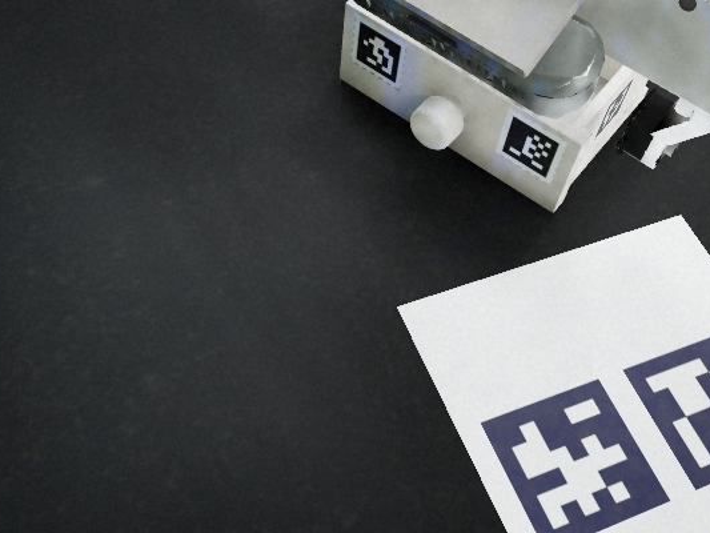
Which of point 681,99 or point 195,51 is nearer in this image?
point 681,99

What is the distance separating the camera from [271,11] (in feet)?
1.363

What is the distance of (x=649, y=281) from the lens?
1.150 ft

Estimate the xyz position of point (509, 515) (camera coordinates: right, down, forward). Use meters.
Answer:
(0.050, 0.081, 0.297)

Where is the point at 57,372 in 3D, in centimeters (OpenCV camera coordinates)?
(-10.1, 3.6, 31.3)

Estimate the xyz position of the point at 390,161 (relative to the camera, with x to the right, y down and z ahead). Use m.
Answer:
(0.015, -0.043, 0.373)

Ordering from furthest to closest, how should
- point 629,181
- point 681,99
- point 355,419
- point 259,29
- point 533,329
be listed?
point 259,29
point 629,181
point 533,329
point 355,419
point 681,99

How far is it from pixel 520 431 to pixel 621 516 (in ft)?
0.139

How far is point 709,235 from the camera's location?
36.5cm

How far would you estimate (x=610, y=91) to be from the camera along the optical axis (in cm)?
34.5

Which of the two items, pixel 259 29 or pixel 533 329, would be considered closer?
pixel 533 329

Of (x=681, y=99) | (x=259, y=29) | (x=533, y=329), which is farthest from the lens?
(x=259, y=29)

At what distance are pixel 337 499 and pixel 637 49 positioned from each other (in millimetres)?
169

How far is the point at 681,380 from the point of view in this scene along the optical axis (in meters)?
0.328

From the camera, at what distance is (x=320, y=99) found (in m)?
0.389

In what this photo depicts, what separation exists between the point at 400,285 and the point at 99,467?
4.87 inches

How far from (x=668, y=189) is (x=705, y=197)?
16 mm

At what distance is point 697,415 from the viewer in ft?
1.054

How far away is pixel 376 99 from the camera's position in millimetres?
389

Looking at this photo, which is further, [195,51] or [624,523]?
[195,51]

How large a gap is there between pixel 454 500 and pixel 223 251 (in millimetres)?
125

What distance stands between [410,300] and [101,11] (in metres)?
0.196

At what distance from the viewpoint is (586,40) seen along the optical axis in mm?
239
